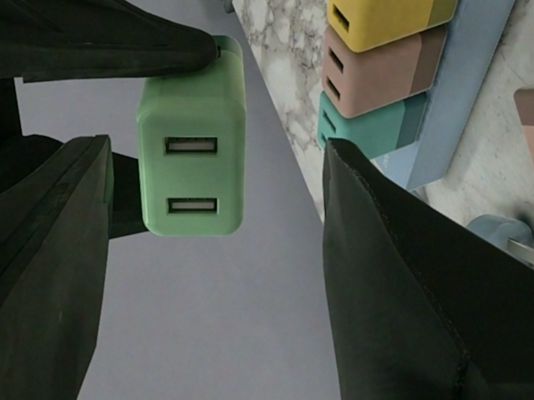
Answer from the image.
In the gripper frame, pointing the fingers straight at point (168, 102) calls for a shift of 0.011 meters left and 0.020 meters up.
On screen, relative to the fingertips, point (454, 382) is lower.
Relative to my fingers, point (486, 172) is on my right.
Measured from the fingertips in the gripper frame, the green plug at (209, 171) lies 0.001 meters left, 0.001 meters up and 0.014 meters forward.
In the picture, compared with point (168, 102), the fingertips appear lower.
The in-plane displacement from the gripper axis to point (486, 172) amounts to 0.140 meters right and 0.062 meters down.
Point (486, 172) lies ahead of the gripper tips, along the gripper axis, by 0.165 meters.
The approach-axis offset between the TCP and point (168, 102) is 0.012 meters.
